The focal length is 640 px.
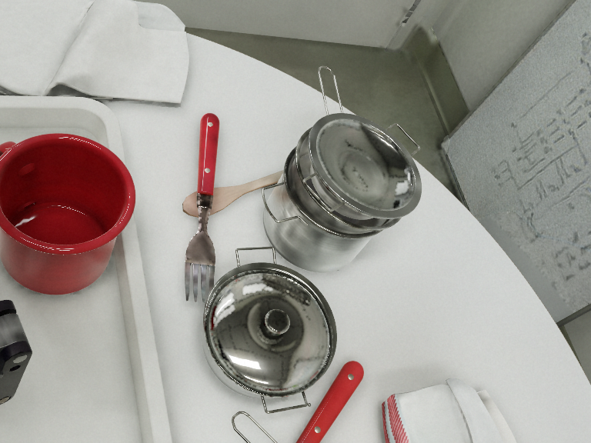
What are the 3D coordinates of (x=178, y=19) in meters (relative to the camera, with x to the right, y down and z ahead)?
(-0.117, -0.202, 0.632)

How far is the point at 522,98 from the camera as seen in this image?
1.53m

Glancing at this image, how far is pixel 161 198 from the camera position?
0.52 m

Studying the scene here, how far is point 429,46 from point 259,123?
1439mm

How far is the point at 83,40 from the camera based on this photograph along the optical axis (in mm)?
541

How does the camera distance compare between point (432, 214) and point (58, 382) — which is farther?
point (432, 214)

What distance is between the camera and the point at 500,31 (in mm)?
1641

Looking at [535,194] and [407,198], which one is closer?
[407,198]

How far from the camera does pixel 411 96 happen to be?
1.87m

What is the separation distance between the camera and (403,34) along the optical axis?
1.89 meters

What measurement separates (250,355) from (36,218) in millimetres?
191

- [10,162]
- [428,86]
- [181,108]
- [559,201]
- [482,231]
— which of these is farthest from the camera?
[428,86]

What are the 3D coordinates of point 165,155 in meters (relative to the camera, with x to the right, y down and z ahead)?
(-0.112, -0.057, 0.548)

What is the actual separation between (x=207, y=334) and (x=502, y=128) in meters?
1.33

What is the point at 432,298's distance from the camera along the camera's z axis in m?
0.57

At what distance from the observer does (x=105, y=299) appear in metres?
0.46

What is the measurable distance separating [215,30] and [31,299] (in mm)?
1424
